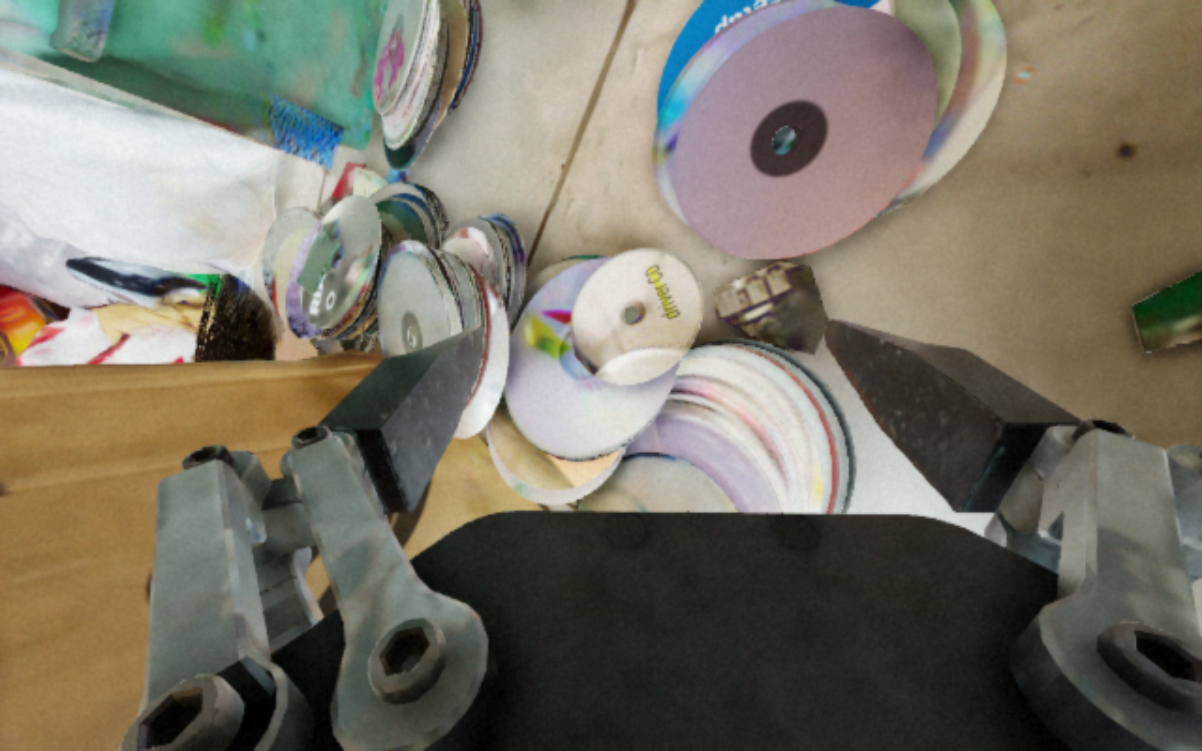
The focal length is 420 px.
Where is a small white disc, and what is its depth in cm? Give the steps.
Position in the image: (662, 338)
Edges: (585, 367), (688, 264)
Size in the image = sqrt((688 - 585)^2 + (367 - 264)^2) = 146 px
True size ≈ 7.9 cm
Distance = focal length * true size / size in the image = 420 * 7.9 / 146 = 22.7 cm
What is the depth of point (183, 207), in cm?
52.7
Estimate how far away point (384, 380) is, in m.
0.085
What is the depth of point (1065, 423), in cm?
6.6
